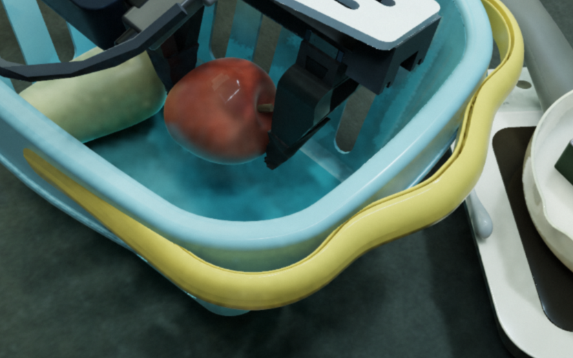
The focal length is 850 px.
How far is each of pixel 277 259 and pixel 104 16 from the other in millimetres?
97

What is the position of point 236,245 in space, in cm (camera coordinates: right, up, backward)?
(-1.6, -2.2, -27.9)

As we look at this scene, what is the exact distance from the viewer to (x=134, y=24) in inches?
10.14

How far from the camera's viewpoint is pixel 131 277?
1.347 ft

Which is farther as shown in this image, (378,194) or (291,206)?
(291,206)

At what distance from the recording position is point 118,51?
253 mm

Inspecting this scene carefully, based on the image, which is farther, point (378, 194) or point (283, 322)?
point (283, 322)

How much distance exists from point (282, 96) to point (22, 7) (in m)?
0.16

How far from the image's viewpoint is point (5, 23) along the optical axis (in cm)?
49.9

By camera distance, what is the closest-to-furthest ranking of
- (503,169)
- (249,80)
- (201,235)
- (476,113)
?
(201,235)
(476,113)
(249,80)
(503,169)

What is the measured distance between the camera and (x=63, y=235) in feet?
1.38

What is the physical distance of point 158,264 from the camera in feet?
0.93

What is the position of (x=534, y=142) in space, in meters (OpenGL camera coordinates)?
(0.113, 0.017, -0.391)

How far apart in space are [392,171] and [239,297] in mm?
71

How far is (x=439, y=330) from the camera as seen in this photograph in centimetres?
40.7

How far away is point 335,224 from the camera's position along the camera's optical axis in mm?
289

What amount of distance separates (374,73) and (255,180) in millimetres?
138
